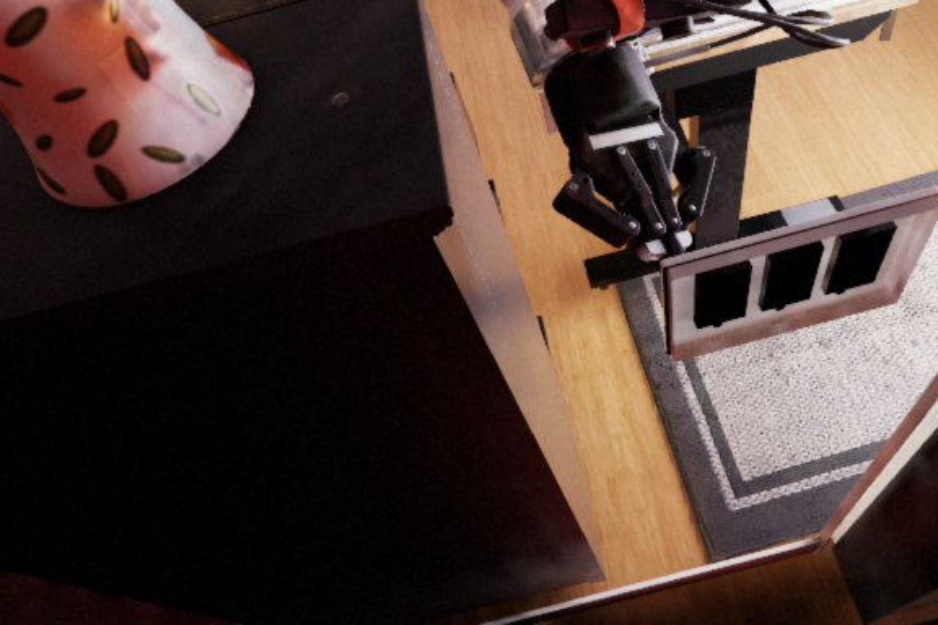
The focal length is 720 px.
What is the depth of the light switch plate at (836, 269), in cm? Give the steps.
Physical span ≈ 17.5 cm
Opposite edges: (663, 313), (927, 241)
Span in the image = √((927 - 663)² + (313 - 241)²) = 274 px
Depth = focal length · physical span / span in the image = 720 · 17.5 / 274 = 46.0 cm
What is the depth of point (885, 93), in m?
2.03
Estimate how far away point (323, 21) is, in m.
0.50
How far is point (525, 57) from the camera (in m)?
0.53
